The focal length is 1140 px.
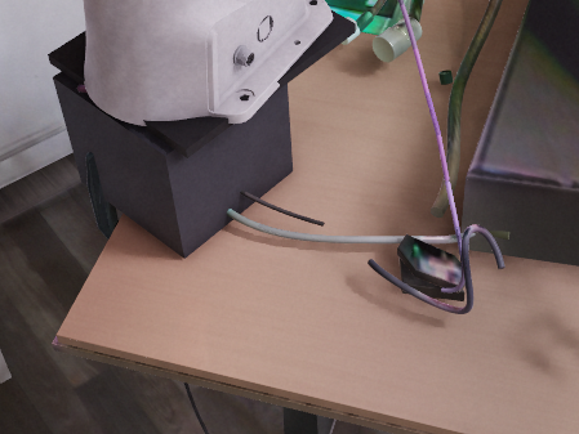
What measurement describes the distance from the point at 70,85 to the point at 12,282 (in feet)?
3.552

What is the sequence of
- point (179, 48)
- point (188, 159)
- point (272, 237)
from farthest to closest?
point (272, 237), point (188, 159), point (179, 48)

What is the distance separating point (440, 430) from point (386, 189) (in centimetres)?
25.5

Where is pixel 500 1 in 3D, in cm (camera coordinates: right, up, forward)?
(21.9, 22.4, 117.0)

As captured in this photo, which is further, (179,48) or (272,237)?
(272,237)

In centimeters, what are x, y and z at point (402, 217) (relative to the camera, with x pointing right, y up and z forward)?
(10.3, 0.0, 103.3)

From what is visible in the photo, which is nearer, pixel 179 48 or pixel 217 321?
pixel 179 48

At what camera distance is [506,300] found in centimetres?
96.5

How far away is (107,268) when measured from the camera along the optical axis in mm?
1015

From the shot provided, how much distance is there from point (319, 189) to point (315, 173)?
0.071ft

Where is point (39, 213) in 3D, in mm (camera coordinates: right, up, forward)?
(-451, 7, 2091)

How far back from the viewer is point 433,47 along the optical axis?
1.181 meters

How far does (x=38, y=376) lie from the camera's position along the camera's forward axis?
186.3 centimetres

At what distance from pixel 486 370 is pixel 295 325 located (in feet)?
0.539

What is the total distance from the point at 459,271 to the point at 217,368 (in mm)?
219

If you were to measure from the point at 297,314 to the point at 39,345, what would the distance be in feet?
3.379

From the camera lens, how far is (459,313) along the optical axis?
0.937m

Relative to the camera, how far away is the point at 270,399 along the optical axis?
936 mm

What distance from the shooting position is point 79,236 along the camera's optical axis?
2051mm

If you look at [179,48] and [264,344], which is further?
[264,344]

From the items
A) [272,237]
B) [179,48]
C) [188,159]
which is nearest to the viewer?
[179,48]

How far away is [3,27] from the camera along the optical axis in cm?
180.5

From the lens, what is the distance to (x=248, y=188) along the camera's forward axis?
103.3 cm
